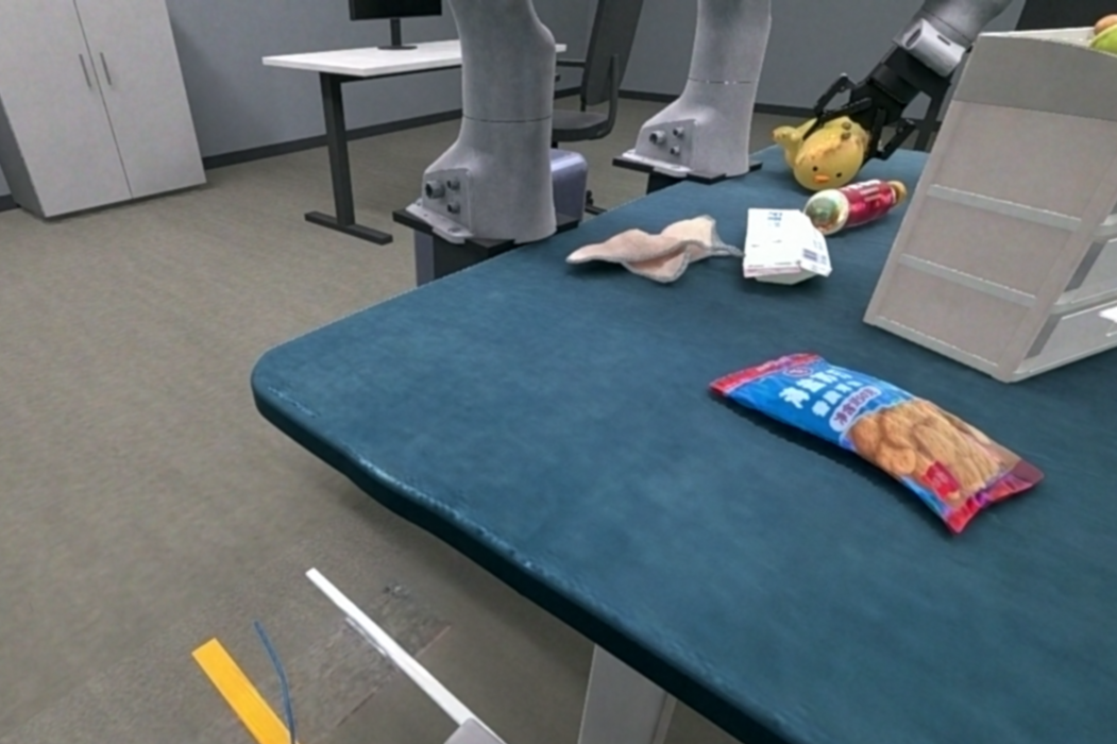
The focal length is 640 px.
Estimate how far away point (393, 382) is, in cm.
54.8
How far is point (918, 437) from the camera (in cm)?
43.2
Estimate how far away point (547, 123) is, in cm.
77.6
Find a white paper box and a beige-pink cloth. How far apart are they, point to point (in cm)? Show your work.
White paper box: at (802, 250), depth ≈ 72.0 cm
Beige-pink cloth: at (696, 238), depth ≈ 75.1 cm
Gap in the image plane ≈ 11.1 cm
Depth gap = 75.1 - 72.0 = 3.1 cm
Straight-line distance = sqrt(gap in the image plane^2 + depth gap^2) = sqrt(11.1^2 + 3.1^2) = 11.5 cm
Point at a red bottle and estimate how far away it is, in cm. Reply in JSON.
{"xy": [828, 212], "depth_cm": 83.8}
